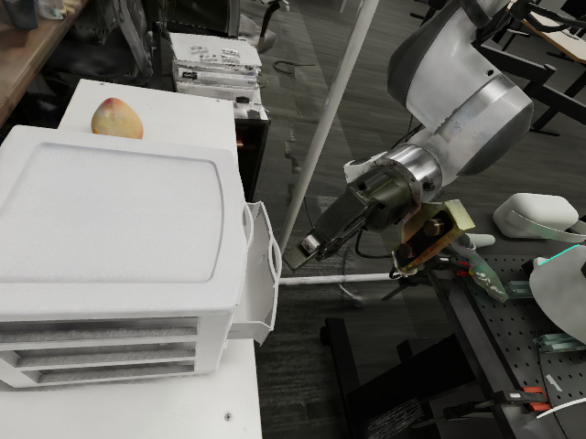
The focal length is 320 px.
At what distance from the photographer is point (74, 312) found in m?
0.203

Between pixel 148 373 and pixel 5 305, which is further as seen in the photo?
pixel 148 373

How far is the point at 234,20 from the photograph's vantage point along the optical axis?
1.474 meters

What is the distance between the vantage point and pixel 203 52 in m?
1.263

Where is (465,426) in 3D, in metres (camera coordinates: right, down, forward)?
(0.562, 0.676, 1.036)

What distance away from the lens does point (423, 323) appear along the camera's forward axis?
1477 millimetres

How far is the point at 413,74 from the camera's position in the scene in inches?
14.76

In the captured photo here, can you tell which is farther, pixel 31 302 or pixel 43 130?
pixel 43 130

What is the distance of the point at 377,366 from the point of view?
4.234 ft

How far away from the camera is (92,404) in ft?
1.027

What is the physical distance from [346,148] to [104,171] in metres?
2.063

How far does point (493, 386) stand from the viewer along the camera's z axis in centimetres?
49.7

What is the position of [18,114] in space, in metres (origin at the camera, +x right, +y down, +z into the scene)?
(-1.358, -0.519, 1.574)

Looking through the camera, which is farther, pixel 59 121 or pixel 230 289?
pixel 59 121

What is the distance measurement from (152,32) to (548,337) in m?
1.907

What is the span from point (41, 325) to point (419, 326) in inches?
59.02

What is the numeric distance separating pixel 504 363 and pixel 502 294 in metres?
0.119

